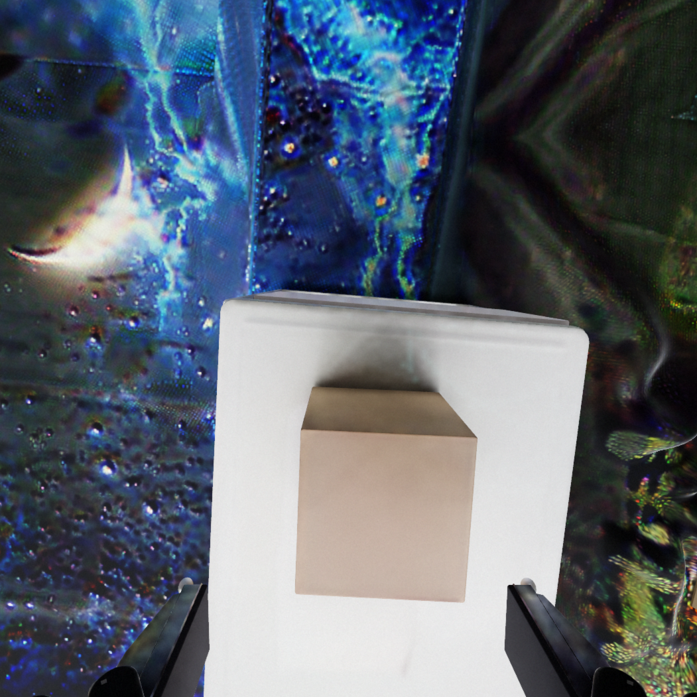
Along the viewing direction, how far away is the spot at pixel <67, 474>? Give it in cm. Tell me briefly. Somewhere near 42.4 centimeters.
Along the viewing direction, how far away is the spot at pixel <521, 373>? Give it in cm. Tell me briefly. Somewhere near 21.2 centimeters.
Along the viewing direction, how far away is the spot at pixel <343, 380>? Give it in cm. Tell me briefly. Somewhere near 21.2 centimeters.
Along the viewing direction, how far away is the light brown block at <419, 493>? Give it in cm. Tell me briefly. Somewhere near 15.6 centimeters.
